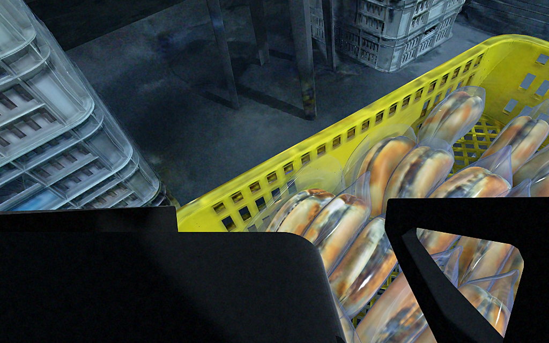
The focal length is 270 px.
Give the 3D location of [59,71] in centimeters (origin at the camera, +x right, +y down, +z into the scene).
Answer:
(-37.8, -17.7, 48.2)

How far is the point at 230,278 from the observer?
2.8 centimetres

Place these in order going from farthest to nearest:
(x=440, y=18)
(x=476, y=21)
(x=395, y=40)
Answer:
(x=476, y=21), (x=440, y=18), (x=395, y=40)

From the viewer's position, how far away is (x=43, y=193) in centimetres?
53.1

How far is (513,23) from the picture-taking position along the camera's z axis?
1.070 m

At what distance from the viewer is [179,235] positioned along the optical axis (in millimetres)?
36

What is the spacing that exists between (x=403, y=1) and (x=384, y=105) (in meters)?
0.727

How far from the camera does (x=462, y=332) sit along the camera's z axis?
0.248ft

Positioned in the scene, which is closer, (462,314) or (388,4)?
(462,314)

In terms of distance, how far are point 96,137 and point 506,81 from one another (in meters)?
0.754

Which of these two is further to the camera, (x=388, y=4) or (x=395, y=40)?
(x=395, y=40)

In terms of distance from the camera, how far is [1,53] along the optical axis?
0.379m

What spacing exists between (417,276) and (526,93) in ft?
1.777

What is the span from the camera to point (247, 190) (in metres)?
0.342

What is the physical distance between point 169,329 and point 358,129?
388 mm

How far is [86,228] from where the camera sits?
0.207 feet

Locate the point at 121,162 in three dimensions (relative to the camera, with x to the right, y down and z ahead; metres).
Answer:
(-0.333, -0.020, 0.596)
